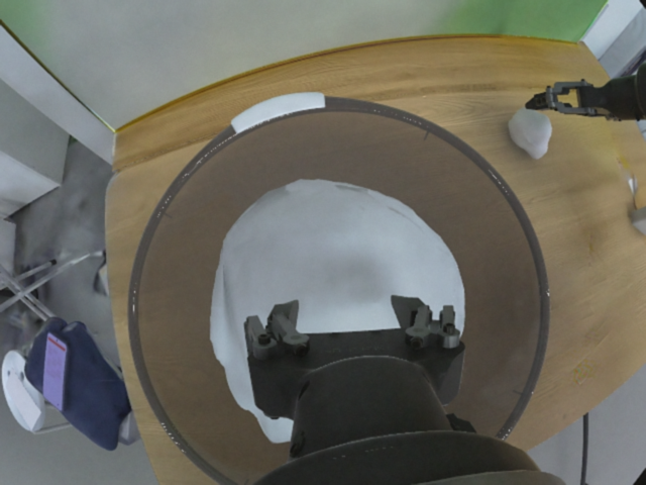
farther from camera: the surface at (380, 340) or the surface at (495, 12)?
The surface at (495, 12)

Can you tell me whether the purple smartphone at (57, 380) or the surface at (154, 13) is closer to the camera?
The surface at (154, 13)

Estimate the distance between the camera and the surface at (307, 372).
Approximately 0.100 m

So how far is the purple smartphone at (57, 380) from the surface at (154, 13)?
Approximately 0.669 m

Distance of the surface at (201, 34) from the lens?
Approximately 0.341 m

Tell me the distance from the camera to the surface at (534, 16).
Approximately 0.407 m

